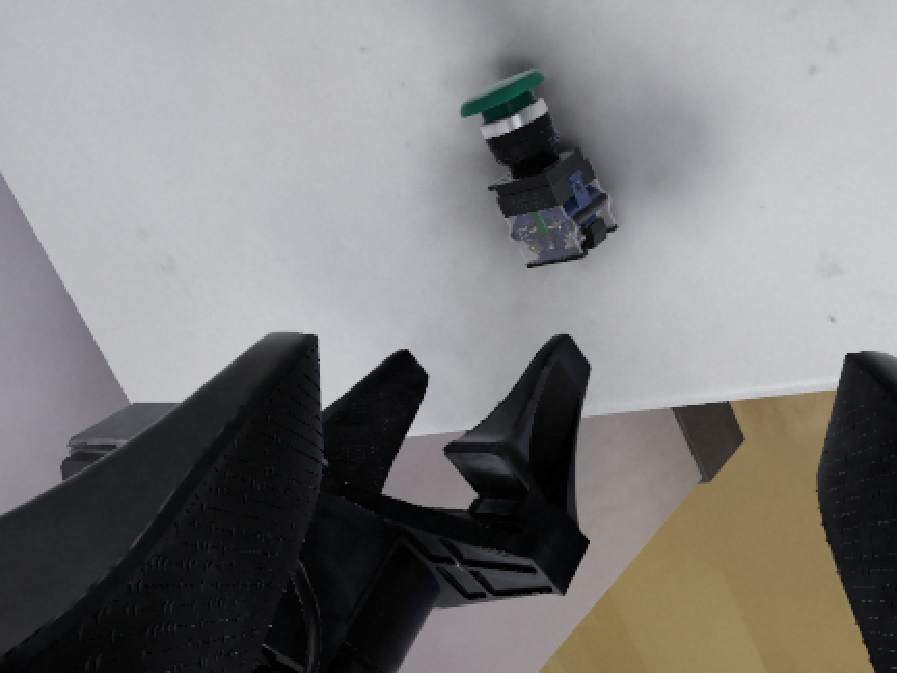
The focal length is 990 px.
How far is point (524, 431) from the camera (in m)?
0.312
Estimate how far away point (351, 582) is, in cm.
29.4
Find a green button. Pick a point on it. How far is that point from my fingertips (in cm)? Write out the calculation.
Where the fingertips would meet: at (585, 395), depth ~ 12.5 cm
Green button: at (563, 212), depth ~ 40.2 cm
Forward = object depth - fingertip depth = 40.2 - 12.5 = 27.7 cm
Right of the fingertips ~ -0.4 cm
Down from the fingertips ~ -4.4 cm
Distance = sqrt(forward**2 + right**2 + down**2) = sqrt(27.7**2 + (-0.4)**2 + (-4.4)**2) = 28.1 cm
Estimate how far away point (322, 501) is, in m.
0.308
